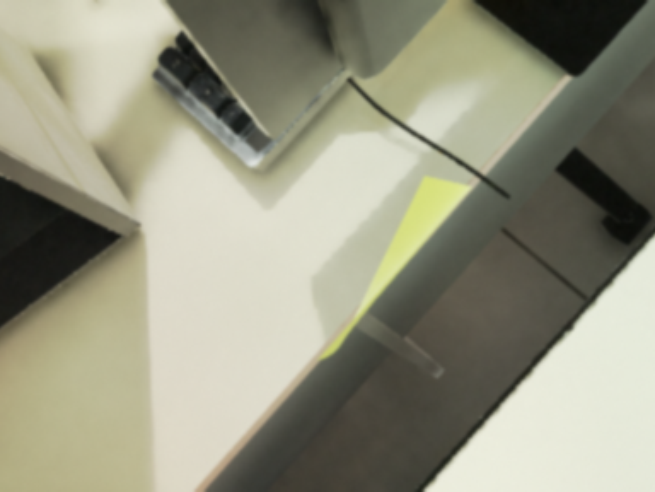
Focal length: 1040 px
- Does the surface at <384, 82> or the yellow sticky note at pixel <422, 217> sit farther from the camera?
- The surface at <384, 82> is deeper.
- How far does the surface at <536, 99> lie from the point of view of this shot in centimeters?
- Depth: 72.6 cm.
- Quick one: depth of the surface at <550, 169> in centimeters?
- The camera is 102.9 cm from the surface at <550, 169>.
- the depth at the surface at <614, 173> in centimeters?
- About 144.8 cm from the camera.
- Can you tell how far the surface at <137, 87> is from the camera in centimeters?
- The depth is 78.9 cm.
- Determine the distance from the surface at <137, 87> to the yellow sticky note at pixel <422, 217>. Measure in centimeters.
- It comes to 44.9 cm.
